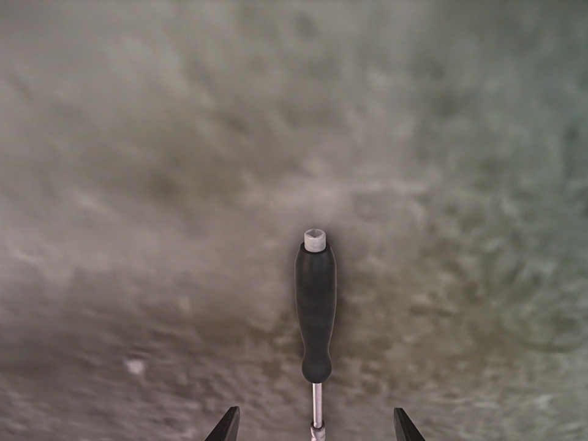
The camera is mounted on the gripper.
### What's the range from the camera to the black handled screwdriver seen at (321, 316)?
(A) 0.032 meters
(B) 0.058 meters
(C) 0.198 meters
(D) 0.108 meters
C

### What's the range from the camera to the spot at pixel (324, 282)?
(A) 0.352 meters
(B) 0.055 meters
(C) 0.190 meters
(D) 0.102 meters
C

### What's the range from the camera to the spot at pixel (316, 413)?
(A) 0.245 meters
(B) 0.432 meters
A

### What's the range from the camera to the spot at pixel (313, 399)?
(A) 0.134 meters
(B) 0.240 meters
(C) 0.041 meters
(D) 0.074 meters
B

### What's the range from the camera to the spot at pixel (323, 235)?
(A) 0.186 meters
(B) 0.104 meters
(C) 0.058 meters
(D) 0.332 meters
A

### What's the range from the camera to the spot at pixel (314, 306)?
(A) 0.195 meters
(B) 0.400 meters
A

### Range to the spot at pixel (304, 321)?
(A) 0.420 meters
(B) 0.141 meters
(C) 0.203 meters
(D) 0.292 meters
C

